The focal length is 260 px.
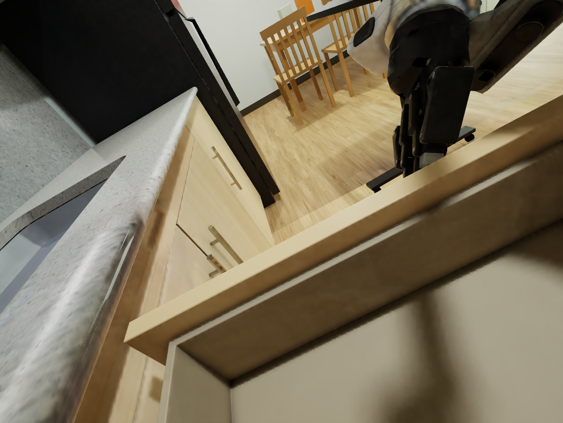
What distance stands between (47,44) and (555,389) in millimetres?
1760

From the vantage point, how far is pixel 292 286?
0.202 meters

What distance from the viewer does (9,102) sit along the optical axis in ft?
3.399

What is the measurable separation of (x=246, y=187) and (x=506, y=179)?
1.257 meters

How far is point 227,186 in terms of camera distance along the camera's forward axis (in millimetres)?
977

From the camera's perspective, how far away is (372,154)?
1.754 meters

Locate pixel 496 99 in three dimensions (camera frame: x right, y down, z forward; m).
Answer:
(1.315, -0.683, 1.602)

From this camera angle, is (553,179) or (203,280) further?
(203,280)

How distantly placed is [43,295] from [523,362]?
1.349 ft

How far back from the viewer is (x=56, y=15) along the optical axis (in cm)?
110.3

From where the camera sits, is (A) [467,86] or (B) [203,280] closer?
(A) [467,86]

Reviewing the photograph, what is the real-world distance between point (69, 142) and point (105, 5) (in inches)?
24.52

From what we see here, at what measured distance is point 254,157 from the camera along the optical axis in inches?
63.88

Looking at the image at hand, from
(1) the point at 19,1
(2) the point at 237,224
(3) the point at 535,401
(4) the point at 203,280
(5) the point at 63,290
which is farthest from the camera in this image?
(1) the point at 19,1

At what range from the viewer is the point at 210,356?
22.8 centimetres

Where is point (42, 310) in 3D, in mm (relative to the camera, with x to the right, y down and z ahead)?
(-220, 91, 240)

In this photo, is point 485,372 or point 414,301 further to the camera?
point 414,301

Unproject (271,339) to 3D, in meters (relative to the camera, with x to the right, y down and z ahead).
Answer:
(-0.009, 0.114, 0.234)

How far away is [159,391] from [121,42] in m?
1.467

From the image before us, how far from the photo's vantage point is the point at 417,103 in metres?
0.251

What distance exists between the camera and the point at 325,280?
8.15 inches

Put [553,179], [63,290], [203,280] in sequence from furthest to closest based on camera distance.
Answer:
[203,280] > [63,290] > [553,179]

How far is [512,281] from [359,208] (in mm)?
141
